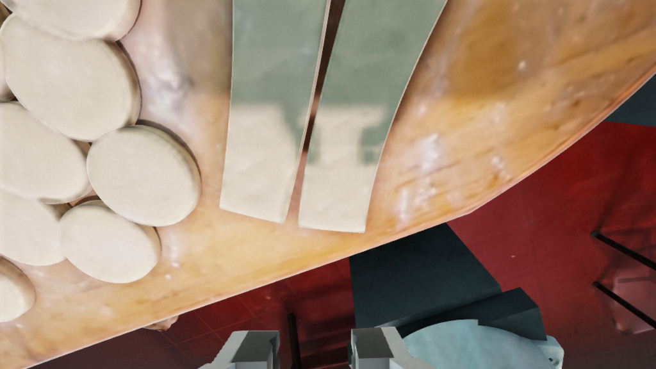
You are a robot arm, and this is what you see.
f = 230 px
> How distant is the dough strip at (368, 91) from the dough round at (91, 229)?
222 mm or so.
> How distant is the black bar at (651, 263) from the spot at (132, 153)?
1442 mm or so.
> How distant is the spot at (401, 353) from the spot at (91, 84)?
202 mm or so.
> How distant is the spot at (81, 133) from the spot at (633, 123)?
866 mm or so.
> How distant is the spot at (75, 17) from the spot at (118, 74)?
30 mm or so.
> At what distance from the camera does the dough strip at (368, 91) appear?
About 133 mm from the camera.
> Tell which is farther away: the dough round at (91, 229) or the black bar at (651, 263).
The black bar, I'd say.
